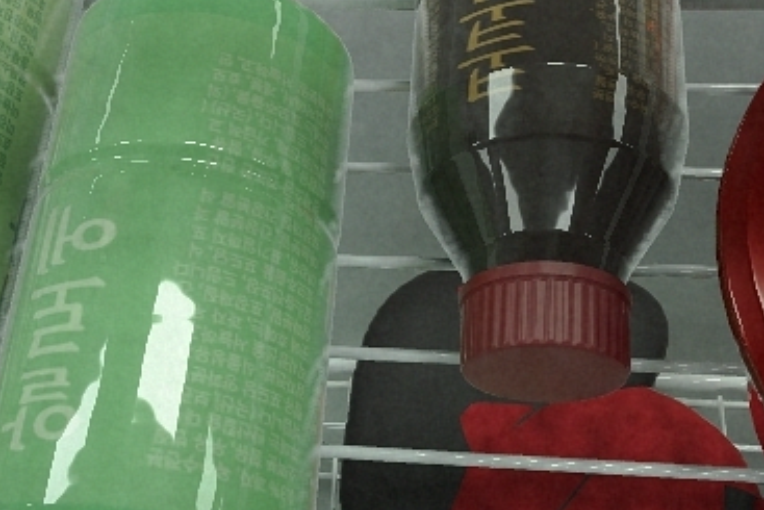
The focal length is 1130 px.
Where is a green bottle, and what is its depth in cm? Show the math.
Location: (217, 273)
Endpoints: (10, 304), (330, 334)
Size in pixels = √((330 - 10)² + (334 - 304)²) = 321 px
Physical size ≈ 5.8 cm
Depth = focal length × physical size / size in pixels = 1130 × 5.8 / 321 = 20.4 cm
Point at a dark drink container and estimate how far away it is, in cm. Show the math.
Location: (561, 105)
Endpoints: (412, 67), (684, 67)
Size in pixels = 684 - 412 = 272 px
Physical size ≈ 5.3 cm
Depth = focal length × physical size / size in pixels = 1130 × 5.3 / 272 = 22.0 cm
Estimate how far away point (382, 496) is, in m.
0.461
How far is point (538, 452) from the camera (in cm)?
45.9
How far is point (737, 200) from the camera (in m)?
0.180
